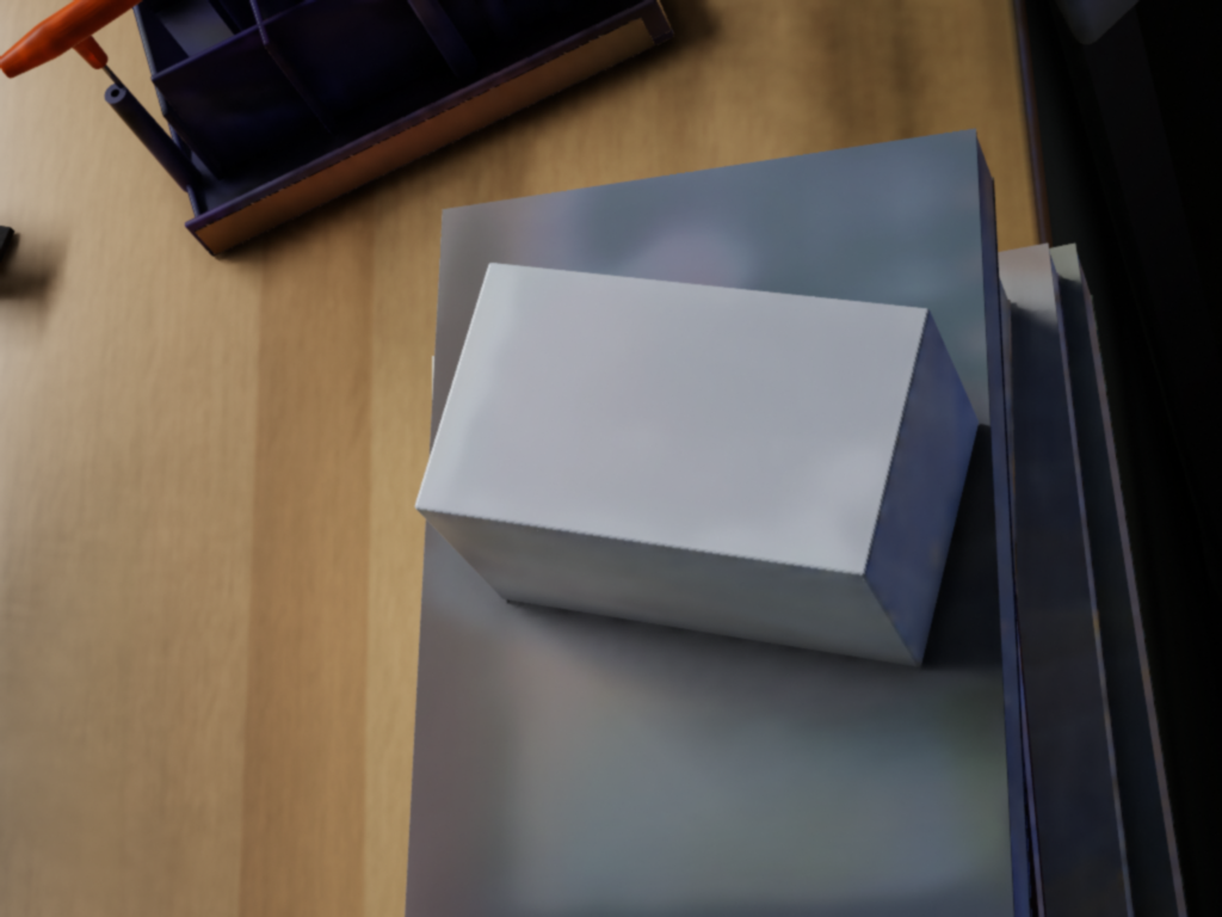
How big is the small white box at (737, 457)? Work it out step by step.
True size ~ 13.4 cm
Edges: (443, 409), (961, 494)
Size in the image = sqrt((961 - 443)**2 + (494 - 409)**2) = 525 px
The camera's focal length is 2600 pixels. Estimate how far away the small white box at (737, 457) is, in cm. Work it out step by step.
Depth = focal length * true size / size in the image = 2600 * 13.4 / 525 = 66.4 cm
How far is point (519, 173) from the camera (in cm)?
98.1
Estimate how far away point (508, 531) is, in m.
0.65
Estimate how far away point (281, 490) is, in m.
0.96
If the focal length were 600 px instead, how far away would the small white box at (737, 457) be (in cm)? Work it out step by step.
Depth = focal length * true size / size in the image = 600 * 13.4 / 525 = 15.3 cm
